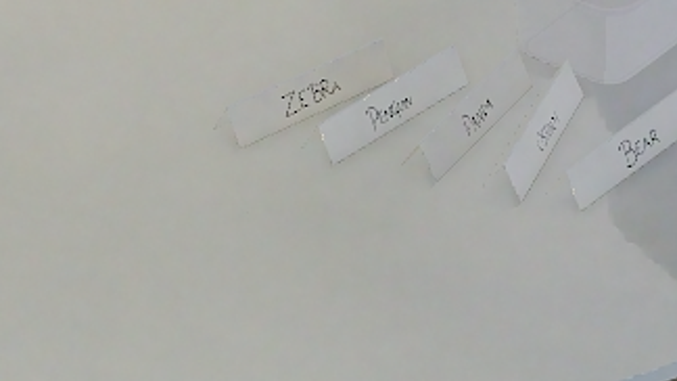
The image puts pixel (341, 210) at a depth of 3.49 m.
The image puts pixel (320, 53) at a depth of 3.72 m.
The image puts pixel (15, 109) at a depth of 3.65 m.
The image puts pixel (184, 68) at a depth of 3.71 m.
